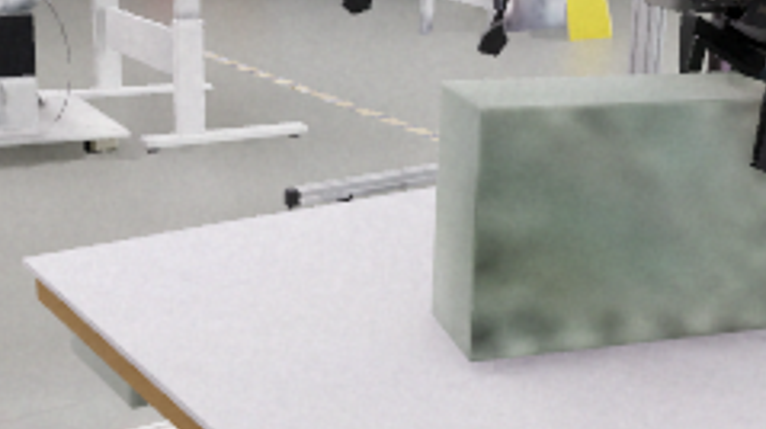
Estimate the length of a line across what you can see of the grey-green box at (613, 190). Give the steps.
Real size ≈ 16.5 cm
Opposite edges: (610, 77), (618, 345)
Size in pixels = √((618 - 610)² + (345 - 77)²) = 268 px
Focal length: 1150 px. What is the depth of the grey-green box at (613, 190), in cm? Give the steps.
Depth = focal length · real size / size in pixels = 1150 · 16.5 / 268 = 70.8 cm
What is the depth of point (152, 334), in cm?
69.2
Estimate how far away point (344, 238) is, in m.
0.881
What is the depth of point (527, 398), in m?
0.633
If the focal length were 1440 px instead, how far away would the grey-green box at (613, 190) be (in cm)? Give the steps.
Depth = focal length · real size / size in pixels = 1440 · 16.5 / 268 = 88.7 cm
